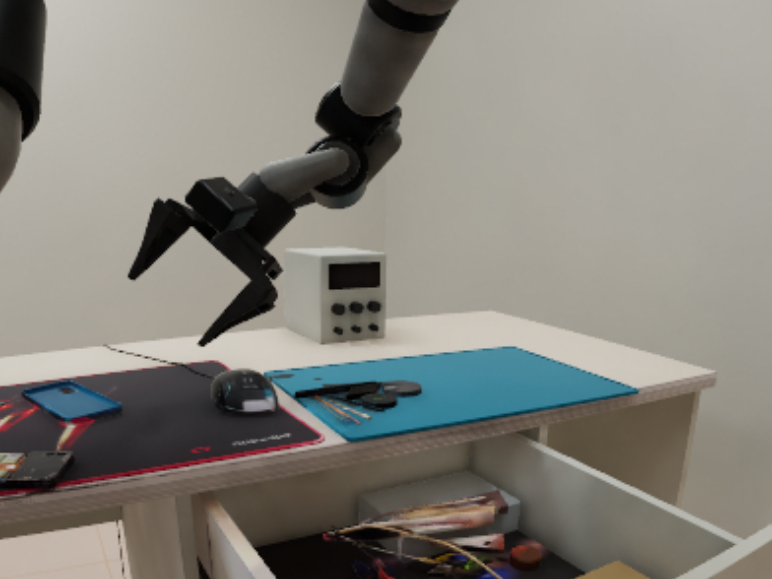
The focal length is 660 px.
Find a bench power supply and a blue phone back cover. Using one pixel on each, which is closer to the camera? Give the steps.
Bench power supply: pixel (329, 284), depth ≈ 111.8 cm
Blue phone back cover: pixel (48, 400), depth ≈ 79.7 cm
Compare the depths: 79.7 < 111.8
Closer to the camera: blue phone back cover
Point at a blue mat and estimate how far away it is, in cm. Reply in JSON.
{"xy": [453, 388], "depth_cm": 87.4}
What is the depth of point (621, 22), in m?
1.521
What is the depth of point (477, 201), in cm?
220.9
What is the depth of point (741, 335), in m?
1.381
